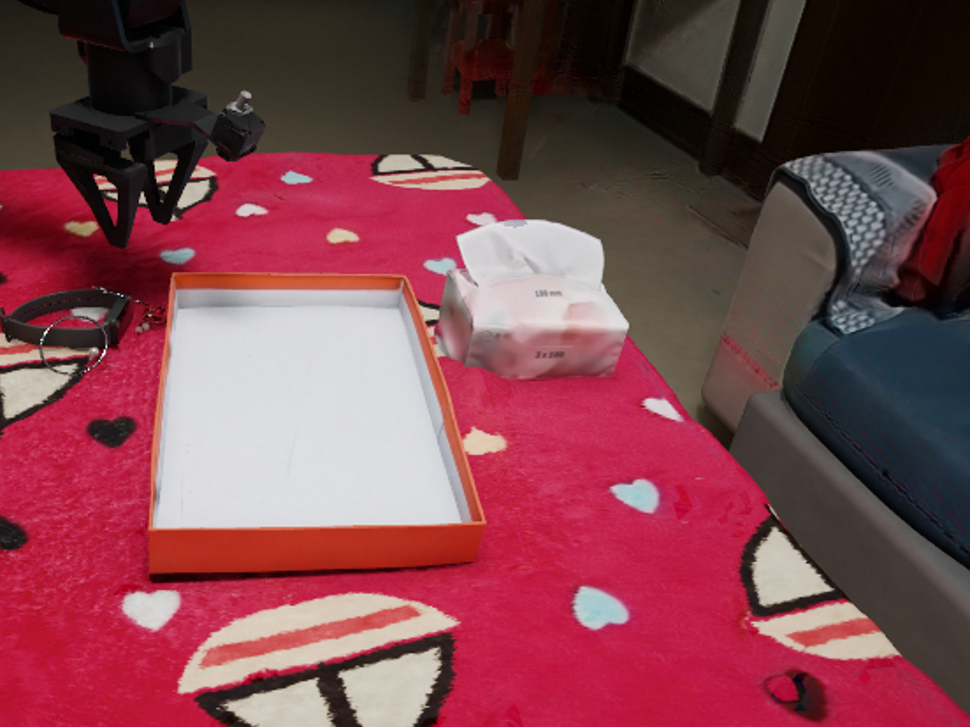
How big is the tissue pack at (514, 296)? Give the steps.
Real size ≈ 13.7 cm
Edges: (446, 281), (626, 321)
Apparent size = sqrt((626 - 446)^2 + (321 - 281)^2) = 184 px
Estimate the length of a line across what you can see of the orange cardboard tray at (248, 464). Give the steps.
Real size ≈ 19.9 cm
Edges: (154, 423), (454, 418)
Apparent size = sqrt((454 - 154)^2 + (423 - 418)^2) = 300 px
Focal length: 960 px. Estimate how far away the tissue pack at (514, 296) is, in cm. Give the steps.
Depth = focal length * real size / apparent size = 960 * 13.7 / 184 = 71.5 cm
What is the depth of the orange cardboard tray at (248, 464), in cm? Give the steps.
Depth = focal length * real size / apparent size = 960 * 19.9 / 300 = 63.7 cm
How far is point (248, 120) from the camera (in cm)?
64.3
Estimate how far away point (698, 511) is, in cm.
61.0
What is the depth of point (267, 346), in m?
0.734
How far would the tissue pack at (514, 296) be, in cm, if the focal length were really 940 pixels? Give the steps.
Depth = focal length * real size / apparent size = 940 * 13.7 / 184 = 70.0 cm
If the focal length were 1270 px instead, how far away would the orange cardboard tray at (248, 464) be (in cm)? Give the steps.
Depth = focal length * real size / apparent size = 1270 * 19.9 / 300 = 84.2 cm
